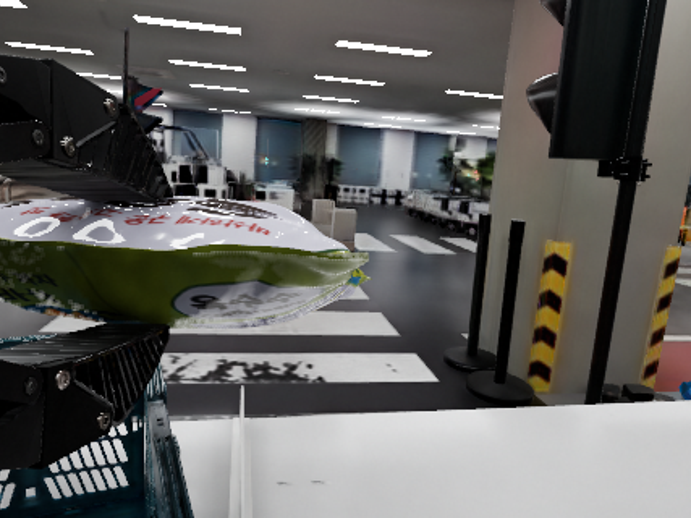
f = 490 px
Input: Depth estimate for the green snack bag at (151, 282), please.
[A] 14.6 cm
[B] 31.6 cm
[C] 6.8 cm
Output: [A]
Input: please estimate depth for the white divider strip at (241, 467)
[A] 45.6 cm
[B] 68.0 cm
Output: [A]
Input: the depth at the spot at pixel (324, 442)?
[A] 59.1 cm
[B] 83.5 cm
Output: [A]
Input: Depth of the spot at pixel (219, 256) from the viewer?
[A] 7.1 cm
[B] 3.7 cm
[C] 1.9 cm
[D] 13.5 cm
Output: [D]
